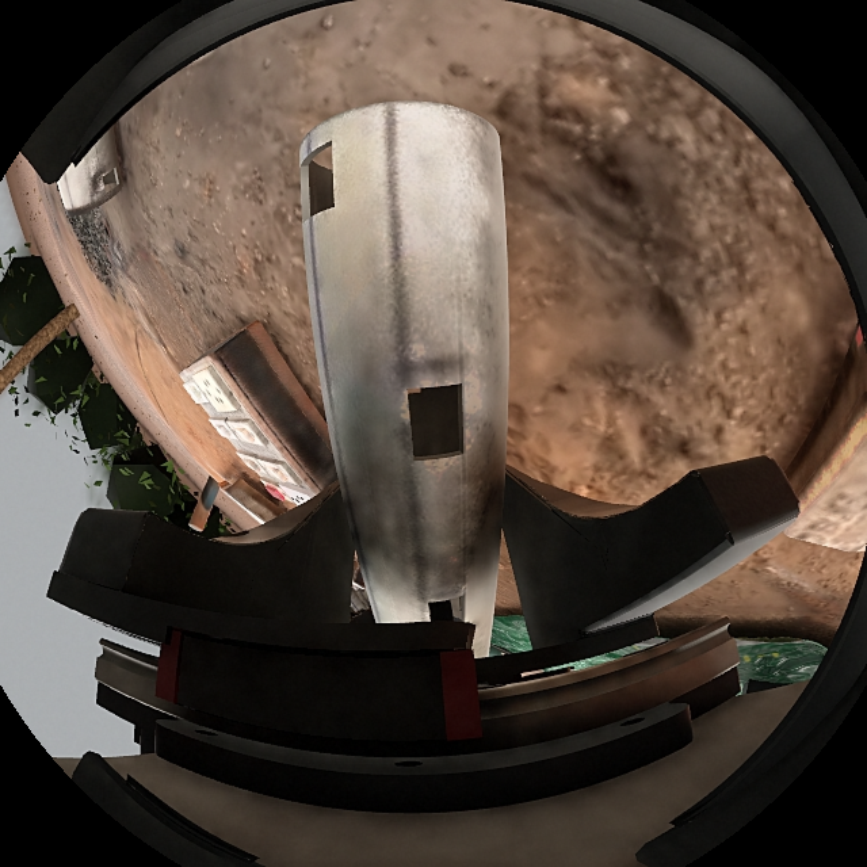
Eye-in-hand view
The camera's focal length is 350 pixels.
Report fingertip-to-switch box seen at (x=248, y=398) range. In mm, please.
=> 162 millimeters
